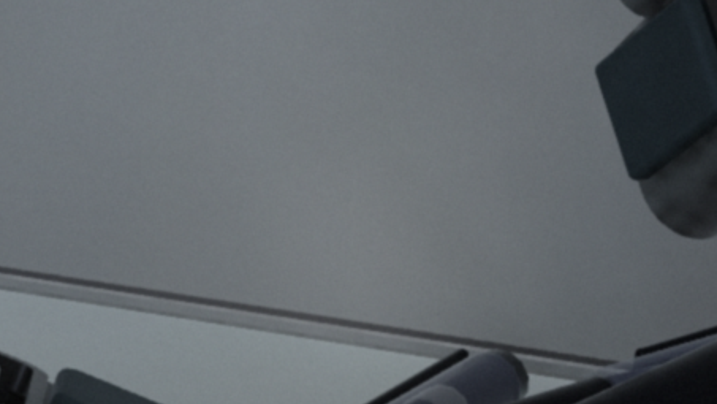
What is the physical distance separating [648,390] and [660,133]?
3.2 cm

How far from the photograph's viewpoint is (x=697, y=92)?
485mm

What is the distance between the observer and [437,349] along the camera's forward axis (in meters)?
0.655

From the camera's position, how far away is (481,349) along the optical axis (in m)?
0.650

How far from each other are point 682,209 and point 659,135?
0.011m

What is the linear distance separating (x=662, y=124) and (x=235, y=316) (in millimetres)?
202

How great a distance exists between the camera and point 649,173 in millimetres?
498

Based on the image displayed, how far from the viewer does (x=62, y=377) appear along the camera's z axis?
48.4 centimetres

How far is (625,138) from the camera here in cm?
49.9

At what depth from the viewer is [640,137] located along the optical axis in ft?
1.628

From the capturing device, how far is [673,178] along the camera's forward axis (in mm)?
495

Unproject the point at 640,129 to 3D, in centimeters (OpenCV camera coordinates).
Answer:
(3.5, -0.9, 49.6)

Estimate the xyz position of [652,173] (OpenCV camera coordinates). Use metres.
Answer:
(0.037, -0.004, 0.498)

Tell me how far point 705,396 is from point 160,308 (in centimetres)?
21.5

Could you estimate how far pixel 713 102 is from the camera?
483 mm

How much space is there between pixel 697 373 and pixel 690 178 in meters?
0.024

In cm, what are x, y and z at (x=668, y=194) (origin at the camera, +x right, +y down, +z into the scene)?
(3.8, -0.1, 49.7)
